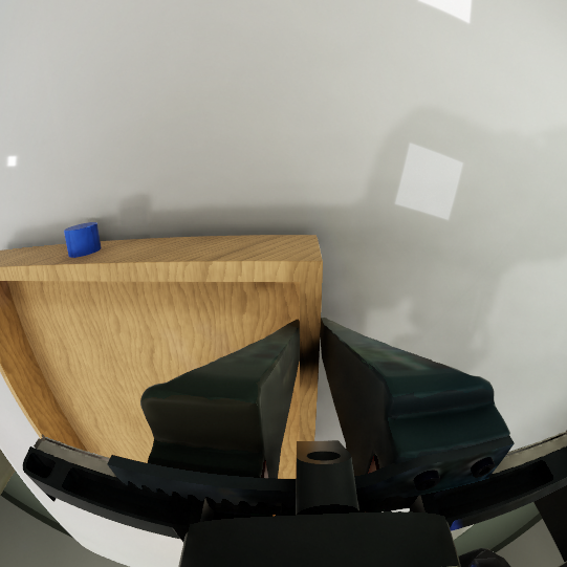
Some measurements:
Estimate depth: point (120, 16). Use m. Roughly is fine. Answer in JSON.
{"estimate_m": 0.10}
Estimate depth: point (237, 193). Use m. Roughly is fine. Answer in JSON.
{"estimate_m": 0.14}
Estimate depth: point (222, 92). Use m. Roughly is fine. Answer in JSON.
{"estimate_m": 0.12}
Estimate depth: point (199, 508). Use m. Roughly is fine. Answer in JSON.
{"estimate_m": 0.05}
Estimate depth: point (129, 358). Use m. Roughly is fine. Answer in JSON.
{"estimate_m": 0.17}
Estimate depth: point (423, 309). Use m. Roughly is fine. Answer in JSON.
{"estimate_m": 0.17}
